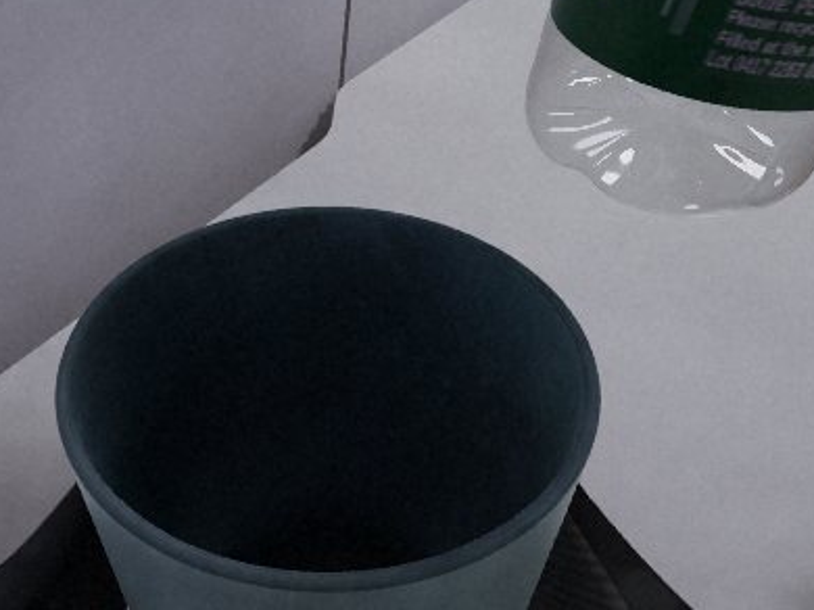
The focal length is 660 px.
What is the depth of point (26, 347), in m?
0.29
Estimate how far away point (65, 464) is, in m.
0.23
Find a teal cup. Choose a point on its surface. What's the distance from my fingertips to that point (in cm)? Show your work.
Where the fingertips would meet: pixel (326, 492), depth ≈ 12.2 cm
Teal cup: pixel (324, 337), depth ≈ 13.6 cm
Ahead = object depth − fingertip depth = 13.6 − 12.2 = 1.4 cm
Right of the fingertips ≈ 0.0 cm
Down from the fingertips ≈ -2.7 cm
Total distance = √(ahead² + right² + down²) = √(1.4² + 0.0² + (-2.7)²) = 3.0 cm
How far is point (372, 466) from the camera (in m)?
0.16
